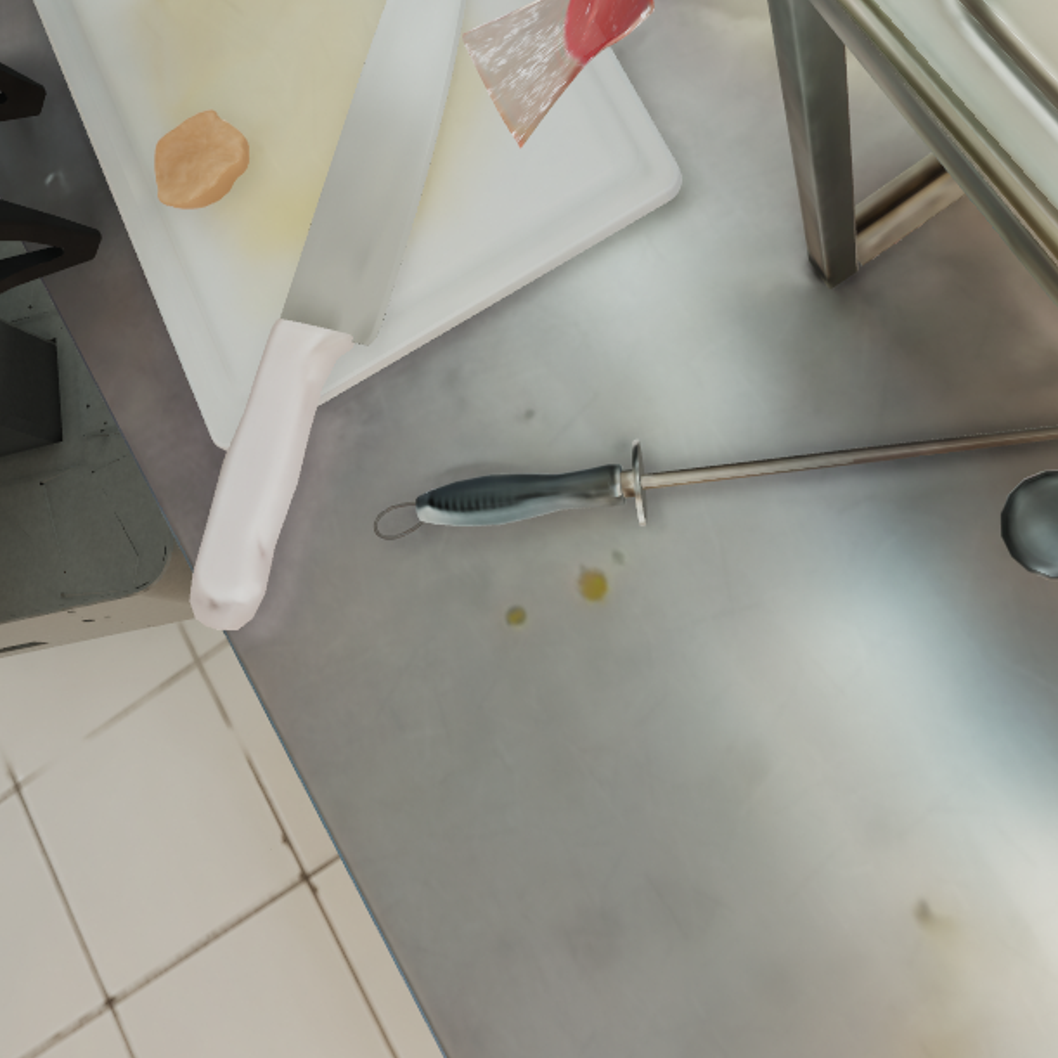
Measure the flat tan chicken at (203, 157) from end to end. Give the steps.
Actual size ≈ 4.9 cm
Opposite edges: (157, 193), (239, 131)
Size in pixels = √((239 − 157)² + (193 − 131)²) = 103 px
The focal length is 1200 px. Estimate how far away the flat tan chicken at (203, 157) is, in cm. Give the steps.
Depth = focal length × actual size ÷ size in pixels = 1200 × 4.9 ÷ 103 = 57.1 cm
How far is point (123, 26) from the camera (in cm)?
61.4
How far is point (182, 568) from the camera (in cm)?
128.6
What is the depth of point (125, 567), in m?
1.272
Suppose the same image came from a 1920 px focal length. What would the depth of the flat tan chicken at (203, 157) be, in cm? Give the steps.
Depth = focal length × actual size ÷ size in pixels = 1920 × 4.9 ÷ 103 = 91.3 cm
